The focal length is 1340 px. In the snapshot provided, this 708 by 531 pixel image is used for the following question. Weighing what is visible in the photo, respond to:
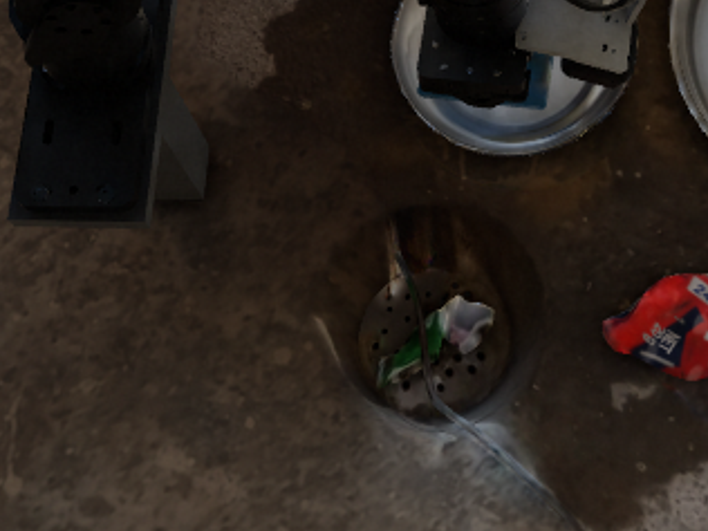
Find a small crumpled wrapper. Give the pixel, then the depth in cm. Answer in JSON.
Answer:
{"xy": [451, 321], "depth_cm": 98.4}

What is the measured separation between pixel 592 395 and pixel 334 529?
194mm

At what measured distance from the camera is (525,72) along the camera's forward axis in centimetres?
78.3

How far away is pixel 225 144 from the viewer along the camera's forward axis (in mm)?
989

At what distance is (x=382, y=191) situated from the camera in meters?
0.97

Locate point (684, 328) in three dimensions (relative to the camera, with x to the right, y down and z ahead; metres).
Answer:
(0.224, 0.042, 0.910)

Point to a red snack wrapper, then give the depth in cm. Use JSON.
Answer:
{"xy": [688, 321], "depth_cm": 91.0}

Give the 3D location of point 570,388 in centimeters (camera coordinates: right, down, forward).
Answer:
(14.7, 8.3, 91.7)

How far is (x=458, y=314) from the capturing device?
98.3 centimetres

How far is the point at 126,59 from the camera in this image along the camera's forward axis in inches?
29.73

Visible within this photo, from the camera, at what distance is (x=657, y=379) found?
0.91 meters

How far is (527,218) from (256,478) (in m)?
0.26

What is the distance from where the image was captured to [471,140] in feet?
3.12

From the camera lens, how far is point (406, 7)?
3.197 ft

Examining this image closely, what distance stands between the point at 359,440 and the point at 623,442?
0.582ft
